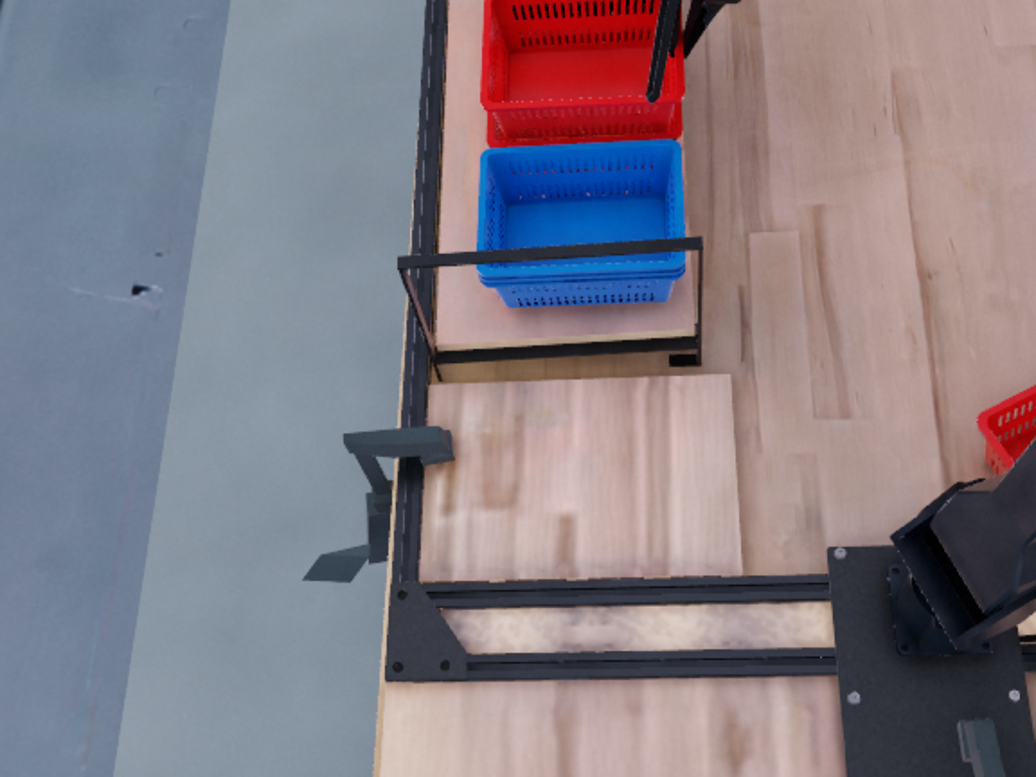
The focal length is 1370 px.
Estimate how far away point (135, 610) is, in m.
1.856
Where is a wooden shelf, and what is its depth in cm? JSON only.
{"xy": [468, 331], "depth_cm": 108.6}
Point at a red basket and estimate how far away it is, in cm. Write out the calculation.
Location: (598, 85)
Opposite edges: (482, 70), (683, 70)
Apparent span = 683 − 482 = 201 px
Physical span ≈ 15.5 cm
Distance = focal length × physical span ÷ apparent span = 1370 × 15.5 ÷ 201 = 105.6 cm
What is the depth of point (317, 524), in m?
1.886
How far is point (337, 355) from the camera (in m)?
2.003
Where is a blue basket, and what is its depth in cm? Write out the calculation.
Location: (554, 218)
Opposite edges: (478, 199), (683, 187)
Apparent span = √((683 − 478)² + (199 − 187)²) = 205 px
Physical span ≈ 15.6 cm
Distance = focal length × physical span ÷ apparent span = 1370 × 15.6 ÷ 205 = 104.3 cm
